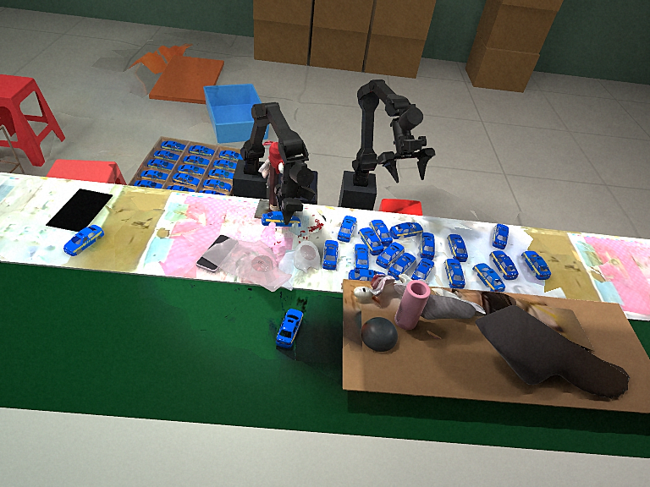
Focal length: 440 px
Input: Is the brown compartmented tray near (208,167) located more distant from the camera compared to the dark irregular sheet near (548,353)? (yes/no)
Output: Yes
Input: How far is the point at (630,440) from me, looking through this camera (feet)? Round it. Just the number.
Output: 4
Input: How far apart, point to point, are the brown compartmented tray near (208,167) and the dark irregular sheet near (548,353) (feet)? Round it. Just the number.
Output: 5
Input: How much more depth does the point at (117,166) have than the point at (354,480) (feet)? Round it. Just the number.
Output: 4
